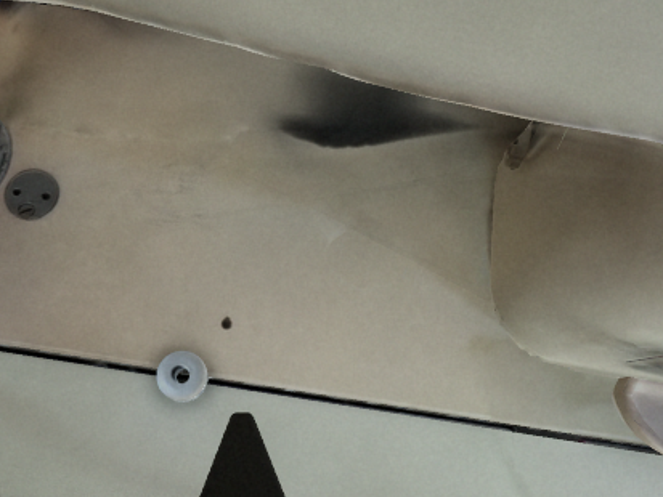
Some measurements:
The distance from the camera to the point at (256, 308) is 221 millimeters.
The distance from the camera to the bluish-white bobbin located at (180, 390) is 192 millimeters.
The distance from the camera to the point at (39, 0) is 80 millimeters.
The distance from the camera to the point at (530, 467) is 219 millimeters.
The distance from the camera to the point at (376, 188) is 253 millimeters.
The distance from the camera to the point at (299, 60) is 87 millimeters.
